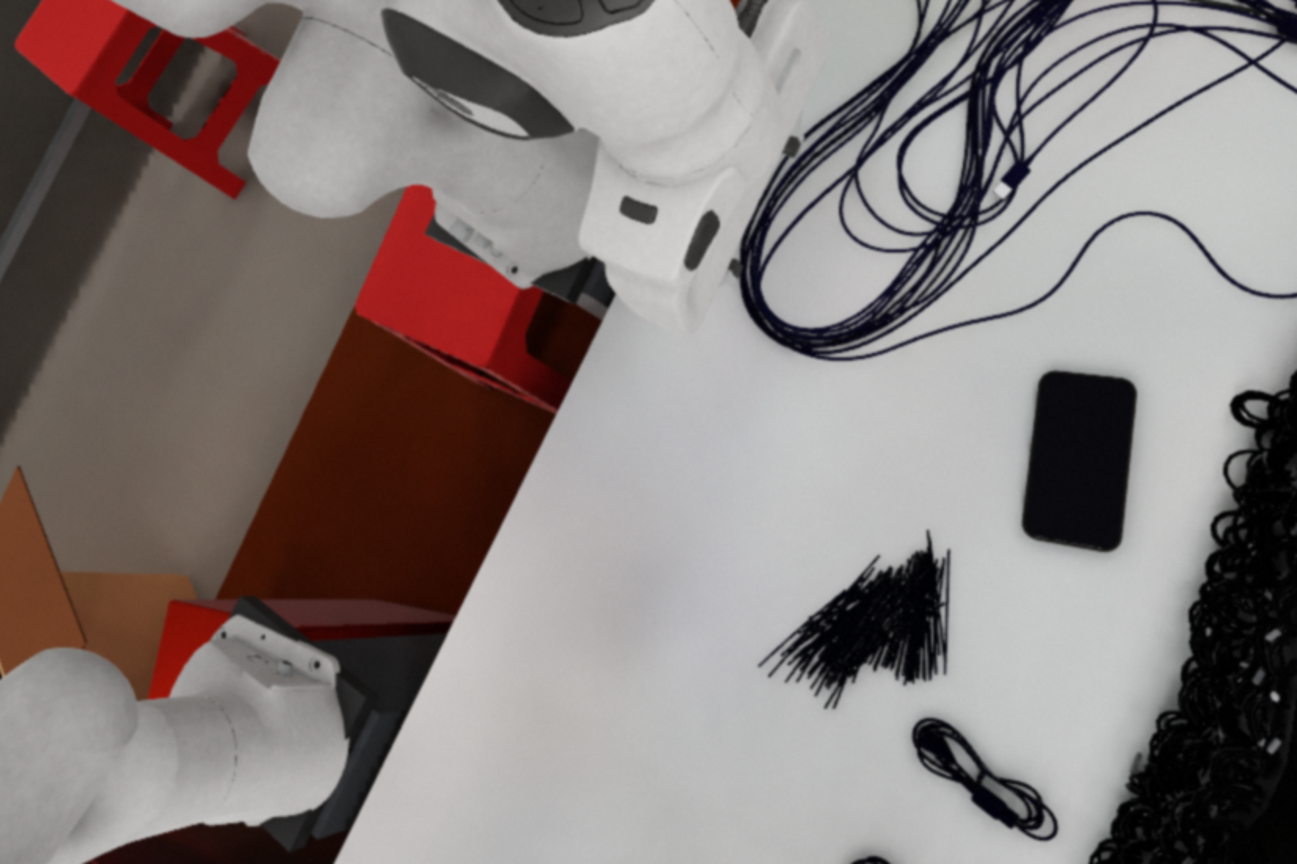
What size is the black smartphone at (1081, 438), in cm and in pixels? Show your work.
Actual size: about 14.0 cm
Opposite edges: (1070, 547), (1089, 373)
Size in the image = sqrt((1089 - 1070)^2 + (547 - 373)^2) = 175 px
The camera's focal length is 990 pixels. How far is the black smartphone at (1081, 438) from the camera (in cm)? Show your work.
Distance from the camera = focal length * actual size / size in the image = 990 * 14.0 / 175 = 79.2 cm
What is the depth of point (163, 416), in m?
2.26
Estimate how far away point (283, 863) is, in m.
1.57
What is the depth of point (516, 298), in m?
1.40
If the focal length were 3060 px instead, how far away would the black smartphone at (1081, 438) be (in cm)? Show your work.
Distance from the camera = focal length * actual size / size in the image = 3060 * 14.0 / 175 = 244.8 cm
